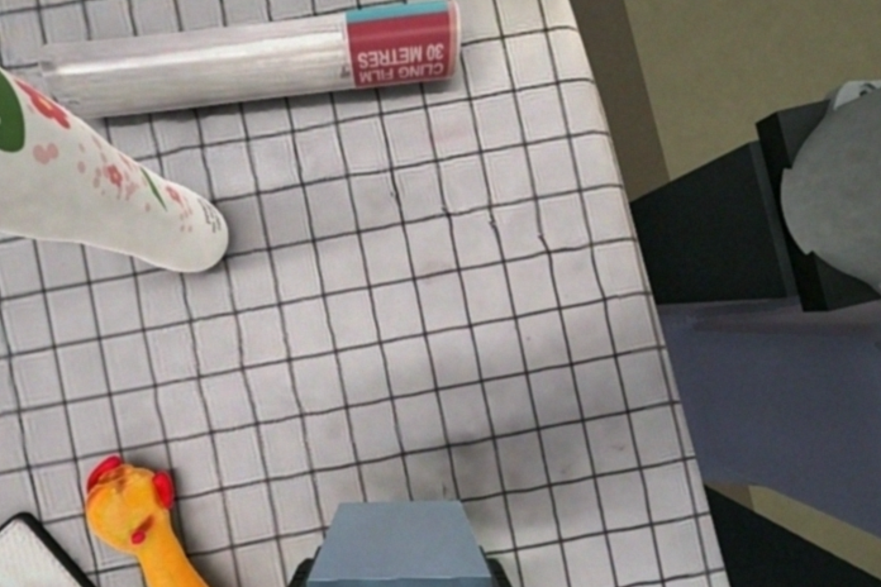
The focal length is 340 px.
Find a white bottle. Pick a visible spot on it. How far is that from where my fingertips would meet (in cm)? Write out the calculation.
Where the fingertips would meet: pixel (400, 567), depth ≈ 16.4 cm
White bottle: pixel (28, 187), depth ≈ 13.2 cm
Forward = object depth - fingertip depth = 13.2 - 16.4 = -3.2 cm
Right of the fingertips ≈ -14.4 cm
Down from the fingertips ≈ -17.0 cm
Straight-line distance = √(forward² + right² + down²) = √((-3.2)² + (-14.4)² + (-17.0)²) = 22.5 cm
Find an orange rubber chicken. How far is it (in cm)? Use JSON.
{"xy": [143, 529], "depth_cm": 25.8}
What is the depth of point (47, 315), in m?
0.29
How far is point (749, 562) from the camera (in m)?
0.45
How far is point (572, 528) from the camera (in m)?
0.29
